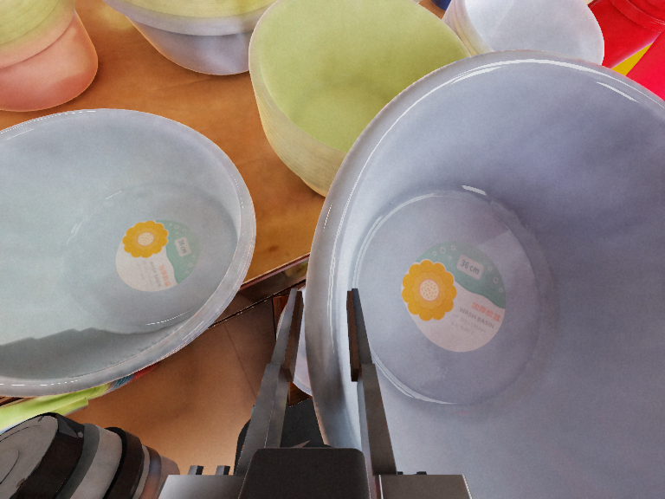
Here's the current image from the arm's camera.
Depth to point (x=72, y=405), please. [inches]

25.3 inches

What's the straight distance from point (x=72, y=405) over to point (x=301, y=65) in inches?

45.9 inches

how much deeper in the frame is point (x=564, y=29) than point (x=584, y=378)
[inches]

9.9 inches

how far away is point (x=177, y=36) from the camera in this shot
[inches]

15.8 inches

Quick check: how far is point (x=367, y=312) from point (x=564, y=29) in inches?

31.2 inches

